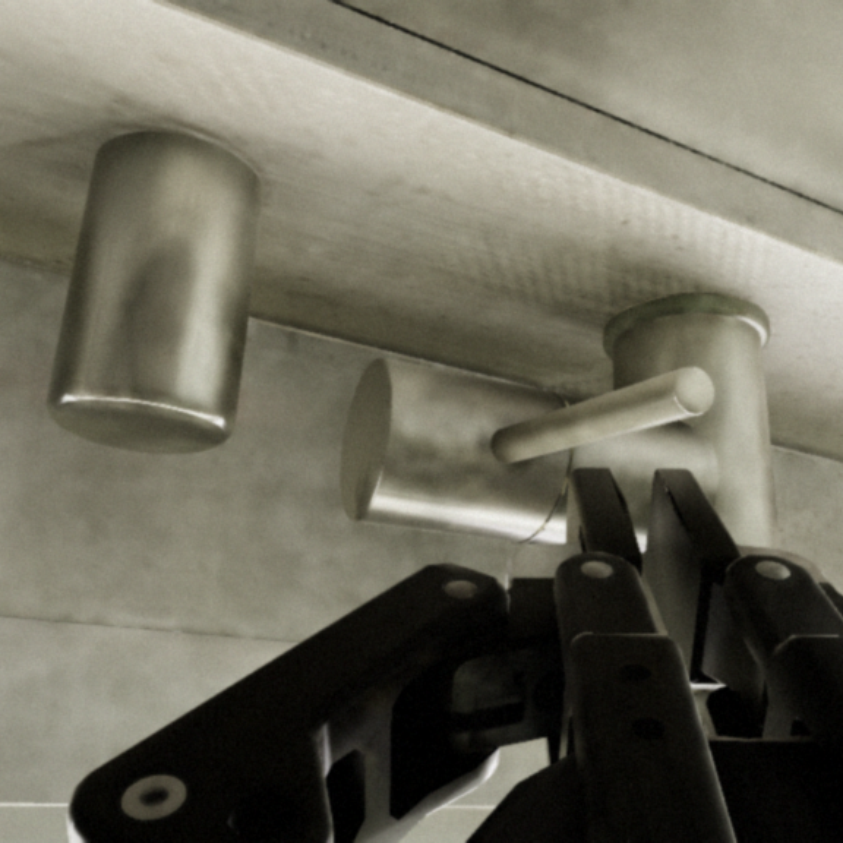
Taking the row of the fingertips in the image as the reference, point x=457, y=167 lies above it.
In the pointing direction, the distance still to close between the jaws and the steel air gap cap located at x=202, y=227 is 63 millimetres.
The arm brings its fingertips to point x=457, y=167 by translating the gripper 31 millimetres to the left, 56 millimetres up and 82 millimetres forward.
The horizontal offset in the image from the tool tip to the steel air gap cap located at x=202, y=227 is 90 millimetres to the left.
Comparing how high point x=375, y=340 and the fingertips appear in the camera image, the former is higher.
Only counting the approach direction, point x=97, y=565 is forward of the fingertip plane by 82 millimetres.
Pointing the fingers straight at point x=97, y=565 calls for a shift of 134 millimetres to the left and 53 millimetres down.
